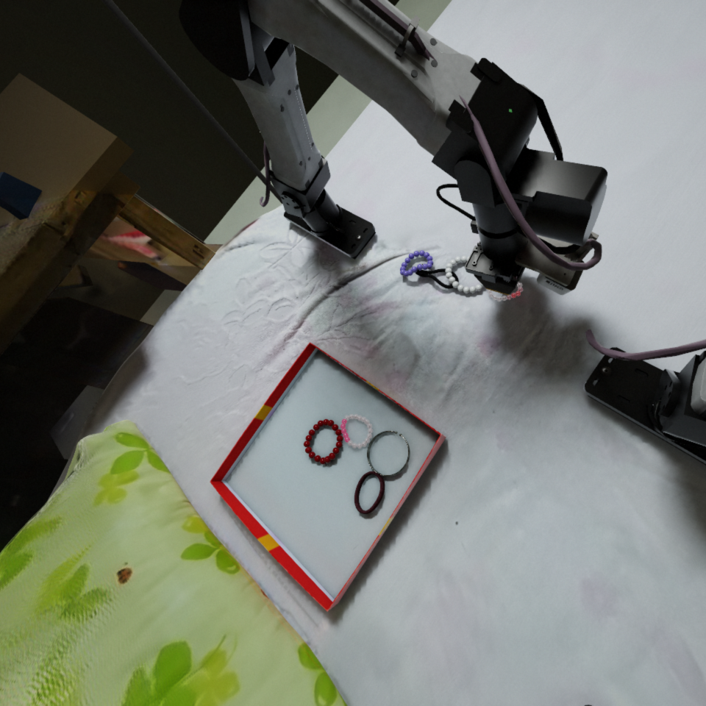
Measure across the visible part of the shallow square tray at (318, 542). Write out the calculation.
Physical span ≈ 27.6 cm
Edge pixels: (267, 550), (380, 390)
Span in pixels = √((380 - 267)² + (550 - 390)²) = 196 px
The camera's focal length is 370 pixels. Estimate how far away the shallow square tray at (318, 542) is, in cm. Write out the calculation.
Distance = focal length · physical span / span in pixels = 370 · 27.6 / 196 = 52.1 cm
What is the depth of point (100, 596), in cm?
47.7
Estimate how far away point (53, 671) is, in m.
0.458
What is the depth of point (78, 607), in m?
0.480
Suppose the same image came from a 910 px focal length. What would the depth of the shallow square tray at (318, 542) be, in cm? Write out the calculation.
Distance = focal length · physical span / span in pixels = 910 · 27.6 / 196 = 128.1 cm
